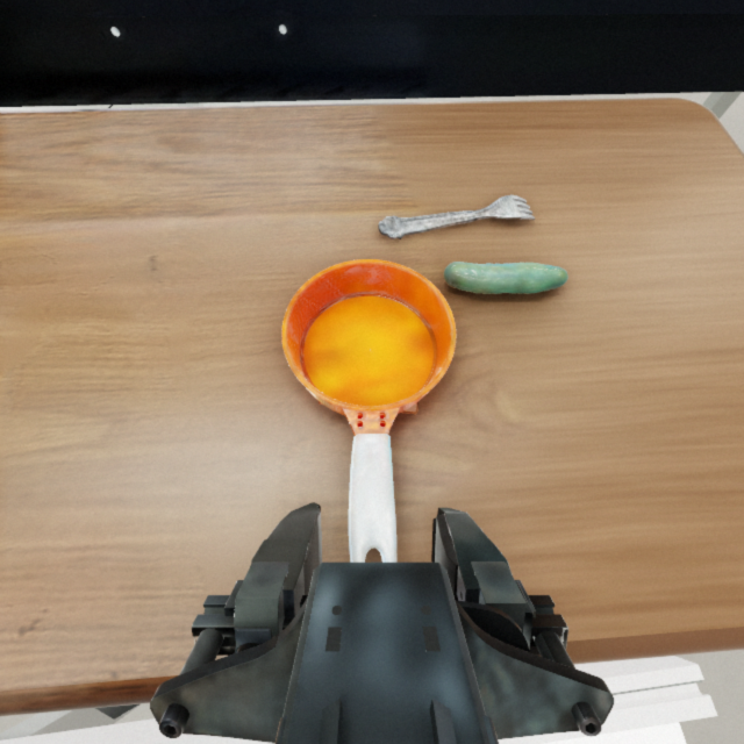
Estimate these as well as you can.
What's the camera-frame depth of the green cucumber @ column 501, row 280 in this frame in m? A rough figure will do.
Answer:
0.22 m.
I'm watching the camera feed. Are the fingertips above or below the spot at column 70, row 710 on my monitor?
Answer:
Above.
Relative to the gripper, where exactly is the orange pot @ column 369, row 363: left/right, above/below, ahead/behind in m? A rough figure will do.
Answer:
0.00 m to the left, then 0.05 m up, then 0.08 m forward.
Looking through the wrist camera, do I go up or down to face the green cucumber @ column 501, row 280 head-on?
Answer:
Up.
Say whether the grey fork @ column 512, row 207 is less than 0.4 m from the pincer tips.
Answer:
Yes.
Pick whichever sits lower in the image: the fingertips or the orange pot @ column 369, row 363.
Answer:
The fingertips.
